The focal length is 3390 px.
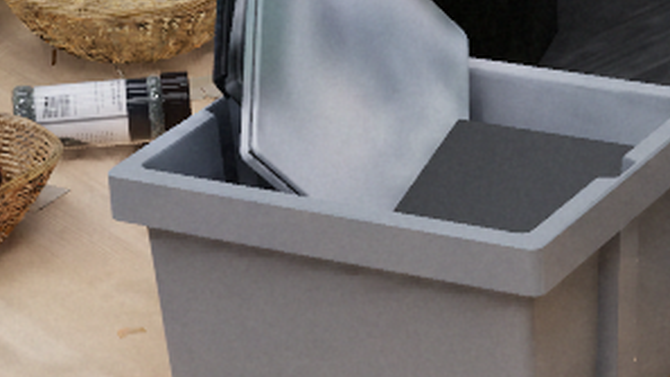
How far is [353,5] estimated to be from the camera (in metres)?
2.065

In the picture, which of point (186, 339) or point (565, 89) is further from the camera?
point (565, 89)

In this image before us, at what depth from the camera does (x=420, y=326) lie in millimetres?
1854

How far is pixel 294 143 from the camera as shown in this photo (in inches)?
75.73

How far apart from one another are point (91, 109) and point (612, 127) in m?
0.423

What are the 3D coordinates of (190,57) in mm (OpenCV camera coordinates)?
(-109, -98, 2554)

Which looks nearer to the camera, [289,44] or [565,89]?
[289,44]

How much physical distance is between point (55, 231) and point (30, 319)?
0.452 feet

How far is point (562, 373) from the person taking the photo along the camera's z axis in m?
1.865

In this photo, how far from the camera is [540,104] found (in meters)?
2.144

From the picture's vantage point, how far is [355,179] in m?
1.965

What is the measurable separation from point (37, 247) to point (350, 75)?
32.3cm

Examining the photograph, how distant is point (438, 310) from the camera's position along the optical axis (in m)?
1.843

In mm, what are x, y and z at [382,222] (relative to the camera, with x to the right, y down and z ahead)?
(25, 18, 1822)

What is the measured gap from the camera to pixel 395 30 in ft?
6.882

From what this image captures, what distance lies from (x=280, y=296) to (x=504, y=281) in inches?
6.21
